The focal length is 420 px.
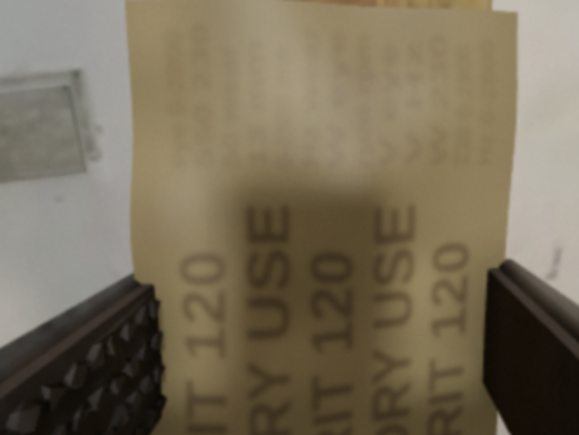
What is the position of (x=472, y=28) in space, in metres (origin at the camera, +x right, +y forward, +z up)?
(0.034, 0.068, 0.034)

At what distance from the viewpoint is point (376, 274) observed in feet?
0.24

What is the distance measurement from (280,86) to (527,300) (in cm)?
5.3

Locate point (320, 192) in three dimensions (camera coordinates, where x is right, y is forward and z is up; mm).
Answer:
(7, 71, 5)

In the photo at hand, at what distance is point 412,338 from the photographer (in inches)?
3.05

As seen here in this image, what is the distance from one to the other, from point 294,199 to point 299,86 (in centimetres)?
1.9

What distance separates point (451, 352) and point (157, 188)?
2.47 inches

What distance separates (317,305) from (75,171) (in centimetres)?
10.1

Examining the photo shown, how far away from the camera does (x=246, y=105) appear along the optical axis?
0.07 meters

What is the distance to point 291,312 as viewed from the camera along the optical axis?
2.96 inches

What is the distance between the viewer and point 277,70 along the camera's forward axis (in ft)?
0.23

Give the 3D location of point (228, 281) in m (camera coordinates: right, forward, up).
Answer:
(-0.009, 0.076, -0.011)

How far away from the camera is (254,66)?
0.07 meters

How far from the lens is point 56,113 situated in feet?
0.46

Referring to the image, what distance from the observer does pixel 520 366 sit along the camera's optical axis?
0.06 meters

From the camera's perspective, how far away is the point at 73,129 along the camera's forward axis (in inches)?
5.49

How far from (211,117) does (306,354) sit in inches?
1.76

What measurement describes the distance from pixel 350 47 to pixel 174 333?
0.06m
